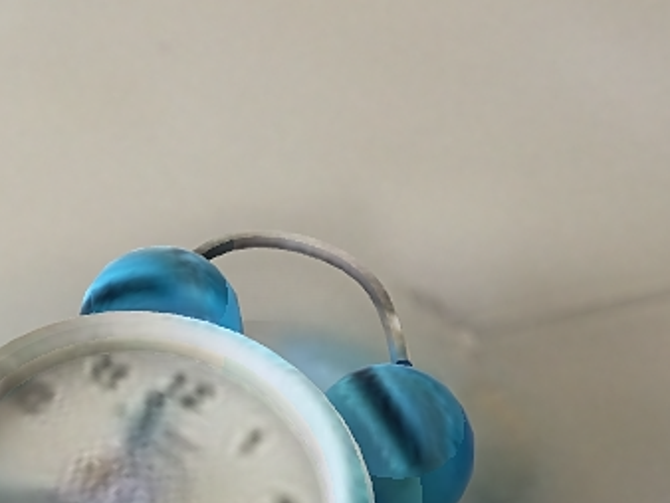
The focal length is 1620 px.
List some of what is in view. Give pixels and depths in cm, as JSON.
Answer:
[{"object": "blue alarm clock", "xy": [117, 474], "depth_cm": 33.7}]

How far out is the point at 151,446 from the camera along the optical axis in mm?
342

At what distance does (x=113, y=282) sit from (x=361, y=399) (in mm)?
67

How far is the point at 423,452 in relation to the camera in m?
0.356

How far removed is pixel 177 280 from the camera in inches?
14.94

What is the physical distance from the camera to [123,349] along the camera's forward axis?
357 mm

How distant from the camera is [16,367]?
348mm

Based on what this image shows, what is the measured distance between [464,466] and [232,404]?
55 millimetres

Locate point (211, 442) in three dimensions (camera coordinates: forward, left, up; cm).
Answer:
(34.4, 2.6, -4.1)

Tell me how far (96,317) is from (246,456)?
47 mm

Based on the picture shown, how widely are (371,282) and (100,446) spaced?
0.087 m

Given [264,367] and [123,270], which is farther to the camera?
[123,270]

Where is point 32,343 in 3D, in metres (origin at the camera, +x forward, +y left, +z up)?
(0.350, 0.066, -0.020)

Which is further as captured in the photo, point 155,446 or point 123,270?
point 123,270

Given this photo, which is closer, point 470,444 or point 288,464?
point 288,464

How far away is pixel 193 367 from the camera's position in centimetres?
35.7

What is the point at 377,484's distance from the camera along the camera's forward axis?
14.00 inches

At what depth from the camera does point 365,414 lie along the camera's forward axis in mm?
358
